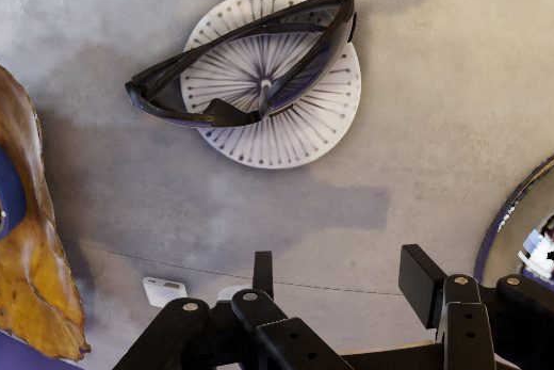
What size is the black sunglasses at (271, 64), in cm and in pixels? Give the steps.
Real size ≈ 11.0 cm
Edge pixels: (154, 117), (355, 27)
Size in pixels = √((355 − 154)² + (117 − 27)²) = 220 px
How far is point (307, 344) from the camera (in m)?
0.083
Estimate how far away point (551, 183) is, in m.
0.198
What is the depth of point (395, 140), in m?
0.220
